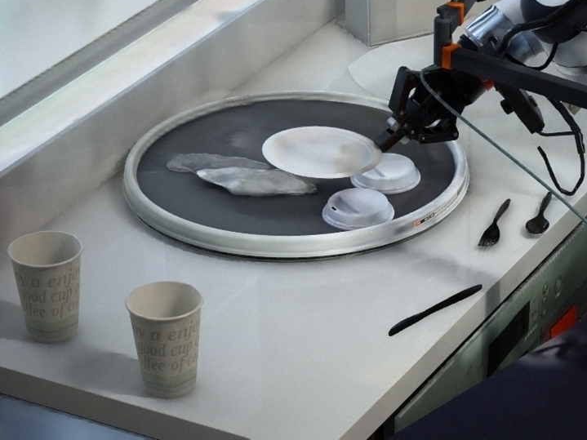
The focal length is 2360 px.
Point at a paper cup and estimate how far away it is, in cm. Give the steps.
Position in the image: (153, 317)
Opposite edges: (164, 281), (164, 398)
Apparent span = 398 - 281 = 117 px
Physical span: about 13.4 cm
Distance from the camera = focal length * physical span / apparent span = 2360 * 13.4 / 117 = 270.3 cm
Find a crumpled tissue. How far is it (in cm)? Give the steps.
Position in the image: (251, 184)
Opposite edges: (166, 167), (315, 185)
Apparent span = sqrt((315 - 166)^2 + (185 - 167)^2) = 150 px
Physical span: about 20.7 cm
Distance from the camera = focal length * physical span / apparent span = 2360 * 20.7 / 150 = 325.7 cm
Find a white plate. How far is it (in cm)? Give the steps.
Position in the image: (301, 147)
Opposite edges: (262, 152), (381, 152)
Apparent span = 381 - 262 = 119 px
Physical span: about 15.2 cm
Distance from the camera = focal length * physical span / apparent span = 2360 * 15.2 / 119 = 301.4 cm
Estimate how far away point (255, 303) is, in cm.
286.3
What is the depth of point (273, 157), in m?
2.98
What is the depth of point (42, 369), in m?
2.73
